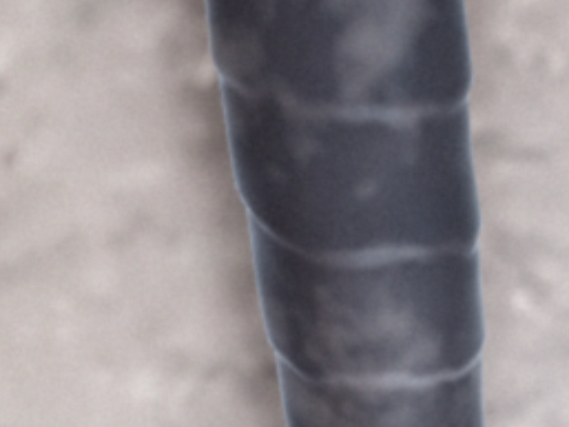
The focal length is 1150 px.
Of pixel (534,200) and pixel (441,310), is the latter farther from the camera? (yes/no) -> No
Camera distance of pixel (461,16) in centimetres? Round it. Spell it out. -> Fourteen centimetres
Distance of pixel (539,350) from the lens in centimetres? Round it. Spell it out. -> Nineteen centimetres
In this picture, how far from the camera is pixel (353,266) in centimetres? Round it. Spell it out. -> Fourteen centimetres
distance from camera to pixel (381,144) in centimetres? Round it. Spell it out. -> Fourteen centimetres
